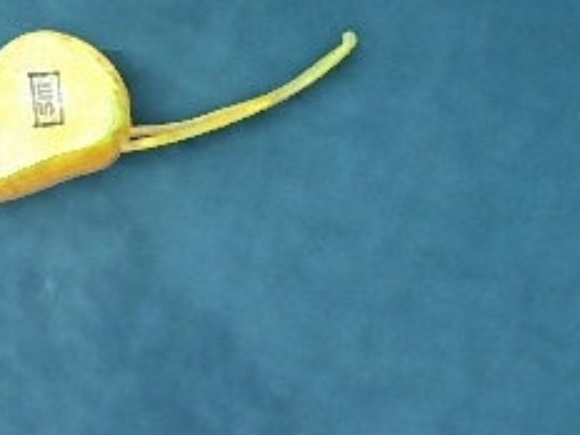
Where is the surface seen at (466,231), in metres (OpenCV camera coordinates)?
(0.076, 0.005, 0.416)

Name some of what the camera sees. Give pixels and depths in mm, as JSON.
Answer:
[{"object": "yellow tape measure", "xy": [28, 116], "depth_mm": 378}]

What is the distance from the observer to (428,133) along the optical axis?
425 millimetres

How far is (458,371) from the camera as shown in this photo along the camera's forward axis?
40.3cm

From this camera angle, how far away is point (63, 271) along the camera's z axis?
403 millimetres

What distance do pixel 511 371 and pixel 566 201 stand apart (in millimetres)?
80

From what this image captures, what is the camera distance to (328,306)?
0.406 meters

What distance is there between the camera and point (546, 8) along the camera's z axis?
0.441 metres

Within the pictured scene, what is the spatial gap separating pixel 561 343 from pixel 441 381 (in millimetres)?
53

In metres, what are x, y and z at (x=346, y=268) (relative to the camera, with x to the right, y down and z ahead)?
(0.023, 0.023, 0.410)

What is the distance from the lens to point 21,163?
1.233 ft

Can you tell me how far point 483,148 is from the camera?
1.393 ft

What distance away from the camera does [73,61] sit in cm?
38.5
